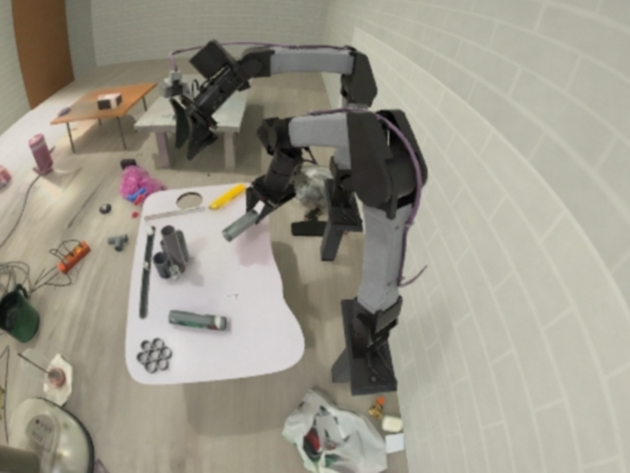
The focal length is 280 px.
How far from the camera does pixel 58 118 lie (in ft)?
3.583

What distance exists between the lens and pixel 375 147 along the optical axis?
32.5 cm

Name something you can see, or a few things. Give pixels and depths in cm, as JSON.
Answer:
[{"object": "tissue", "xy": [64, 363], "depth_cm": 59.6}, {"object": "pink plastic bag", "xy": [129, 183], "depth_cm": 112.8}, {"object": "orange table", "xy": [89, 101], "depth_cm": 125.8}, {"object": "pipe", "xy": [236, 227], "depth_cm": 64.4}]

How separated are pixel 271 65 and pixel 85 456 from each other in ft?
3.596

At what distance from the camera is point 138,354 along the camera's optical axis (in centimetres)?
47.6

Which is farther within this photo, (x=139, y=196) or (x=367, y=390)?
(x=139, y=196)

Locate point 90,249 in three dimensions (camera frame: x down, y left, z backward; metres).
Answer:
(0.057, 0.905, -0.898)

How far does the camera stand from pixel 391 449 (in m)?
0.635

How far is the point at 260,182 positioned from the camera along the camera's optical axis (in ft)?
2.087

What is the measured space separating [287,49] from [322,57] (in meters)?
0.075

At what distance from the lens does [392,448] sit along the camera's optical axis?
2.092 ft

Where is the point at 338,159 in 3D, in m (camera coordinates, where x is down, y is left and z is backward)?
(-0.206, -0.062, -0.741)

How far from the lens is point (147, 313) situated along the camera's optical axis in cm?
55.4

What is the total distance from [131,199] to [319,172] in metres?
0.854

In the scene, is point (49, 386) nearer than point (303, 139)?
No

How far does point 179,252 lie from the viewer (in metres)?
0.599

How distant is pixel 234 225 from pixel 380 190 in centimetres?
40.7

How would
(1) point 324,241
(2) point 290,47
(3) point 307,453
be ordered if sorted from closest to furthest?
1. (2) point 290,47
2. (3) point 307,453
3. (1) point 324,241
